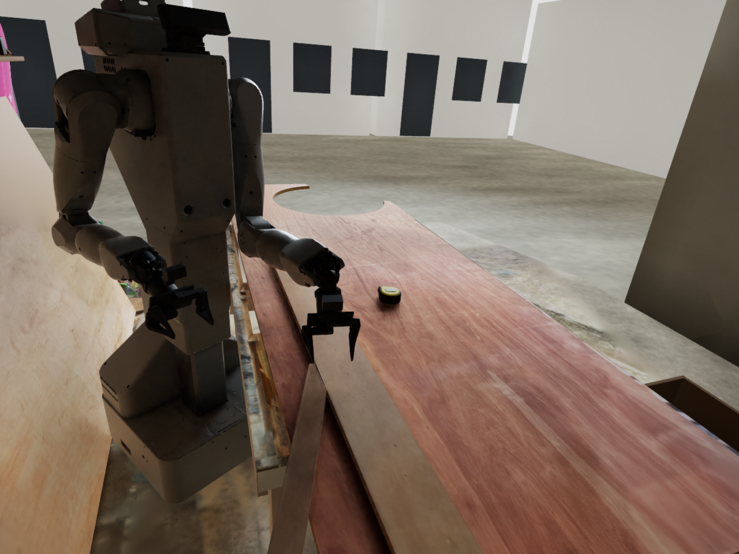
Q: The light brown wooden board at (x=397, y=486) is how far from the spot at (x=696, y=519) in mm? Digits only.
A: 507
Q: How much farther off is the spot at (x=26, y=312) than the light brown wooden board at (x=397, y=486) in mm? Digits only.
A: 773
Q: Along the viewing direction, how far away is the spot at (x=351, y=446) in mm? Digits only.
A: 839
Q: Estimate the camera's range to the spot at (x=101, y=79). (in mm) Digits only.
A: 1092
